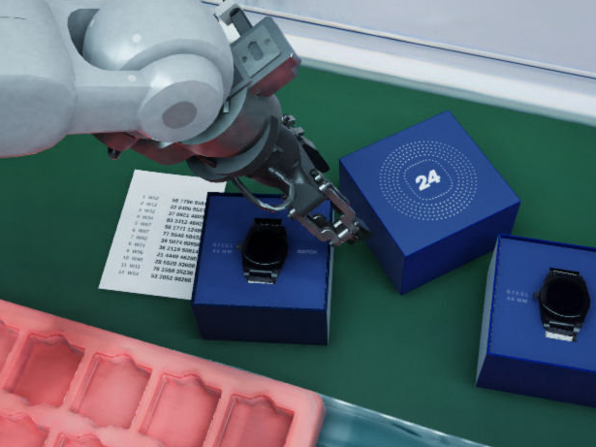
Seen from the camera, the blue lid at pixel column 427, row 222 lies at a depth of 805 millimetres.
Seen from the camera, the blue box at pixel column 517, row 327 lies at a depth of 751 millimetres.
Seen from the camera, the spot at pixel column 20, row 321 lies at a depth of 820 millimetres.
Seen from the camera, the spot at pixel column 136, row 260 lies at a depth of 883 millimetres.
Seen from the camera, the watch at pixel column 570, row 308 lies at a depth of 747 millimetres.
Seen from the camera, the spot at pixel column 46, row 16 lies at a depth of 513 millimetres.
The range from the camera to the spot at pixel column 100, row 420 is 794 millimetres.
